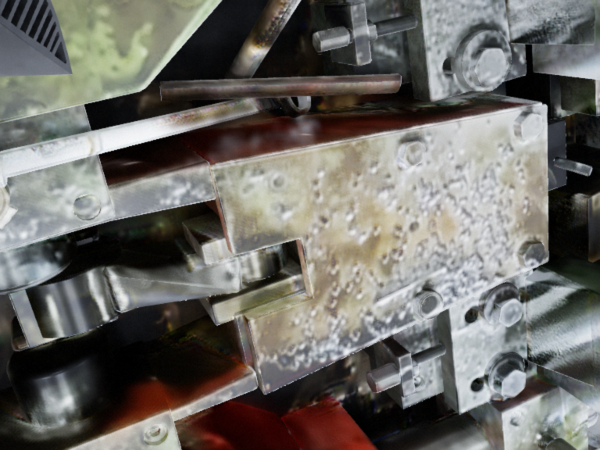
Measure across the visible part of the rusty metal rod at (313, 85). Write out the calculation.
Real size ~ 16.8 cm
Edge pixels: (160, 91), (400, 82)
Size in the image = sqrt((400 - 160)**2 + (91 - 82)**2) = 240 px
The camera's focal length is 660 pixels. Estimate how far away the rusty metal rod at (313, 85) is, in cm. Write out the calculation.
Depth = focal length * real size / size in the image = 660 * 16.8 / 240 = 46.2 cm
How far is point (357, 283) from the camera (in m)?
0.47
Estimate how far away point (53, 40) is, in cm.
15.3
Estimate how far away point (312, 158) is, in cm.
42.4
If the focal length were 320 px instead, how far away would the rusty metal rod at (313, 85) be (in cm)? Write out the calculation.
Depth = focal length * real size / size in the image = 320 * 16.8 / 240 = 22.4 cm
